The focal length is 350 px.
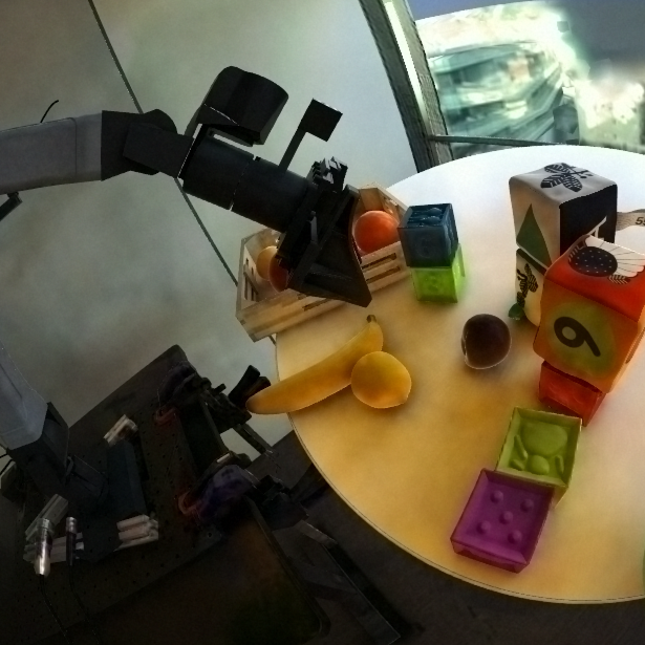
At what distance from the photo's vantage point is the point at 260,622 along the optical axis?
23.5 centimetres

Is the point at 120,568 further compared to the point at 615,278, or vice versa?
the point at 120,568

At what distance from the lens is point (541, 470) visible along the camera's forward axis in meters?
0.184

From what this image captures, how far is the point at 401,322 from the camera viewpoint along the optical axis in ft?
1.380

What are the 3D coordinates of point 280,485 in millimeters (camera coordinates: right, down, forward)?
(-51, 194, 383)

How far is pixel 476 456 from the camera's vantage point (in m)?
0.262

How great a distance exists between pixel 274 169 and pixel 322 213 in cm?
9.1

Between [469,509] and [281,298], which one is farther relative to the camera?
[281,298]

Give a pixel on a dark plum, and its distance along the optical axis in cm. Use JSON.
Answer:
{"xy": [493, 334], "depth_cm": 29.0}

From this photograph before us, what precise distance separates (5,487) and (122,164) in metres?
0.753

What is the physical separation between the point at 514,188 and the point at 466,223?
10.87 inches

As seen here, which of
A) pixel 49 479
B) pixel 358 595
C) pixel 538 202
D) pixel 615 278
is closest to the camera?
pixel 615 278

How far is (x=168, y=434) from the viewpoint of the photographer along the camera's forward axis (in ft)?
1.494

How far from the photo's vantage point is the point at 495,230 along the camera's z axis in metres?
0.485

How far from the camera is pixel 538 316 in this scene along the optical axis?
0.311 meters

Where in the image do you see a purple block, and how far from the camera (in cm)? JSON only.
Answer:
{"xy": [496, 521], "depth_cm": 17.6}

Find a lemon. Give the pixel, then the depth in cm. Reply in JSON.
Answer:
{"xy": [390, 378], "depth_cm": 30.4}

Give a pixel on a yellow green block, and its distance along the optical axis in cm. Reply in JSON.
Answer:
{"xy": [522, 452], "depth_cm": 20.0}

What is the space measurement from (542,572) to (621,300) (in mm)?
197

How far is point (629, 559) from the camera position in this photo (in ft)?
0.450

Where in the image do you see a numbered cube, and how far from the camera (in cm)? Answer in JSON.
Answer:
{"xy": [580, 305], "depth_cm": 17.8}

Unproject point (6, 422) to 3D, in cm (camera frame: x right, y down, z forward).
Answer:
(-34.1, 11.3, 25.6)

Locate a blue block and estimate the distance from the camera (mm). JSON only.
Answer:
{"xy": [429, 229], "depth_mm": 353}
